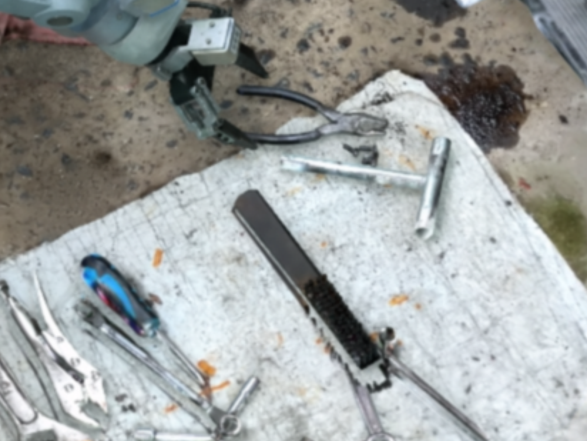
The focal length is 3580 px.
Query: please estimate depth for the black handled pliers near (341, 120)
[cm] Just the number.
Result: 374
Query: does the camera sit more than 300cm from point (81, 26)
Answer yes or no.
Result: yes
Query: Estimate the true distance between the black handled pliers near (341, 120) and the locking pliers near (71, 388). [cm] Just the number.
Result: 42
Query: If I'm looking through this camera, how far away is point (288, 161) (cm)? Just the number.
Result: 371
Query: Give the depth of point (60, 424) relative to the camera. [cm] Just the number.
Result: 356
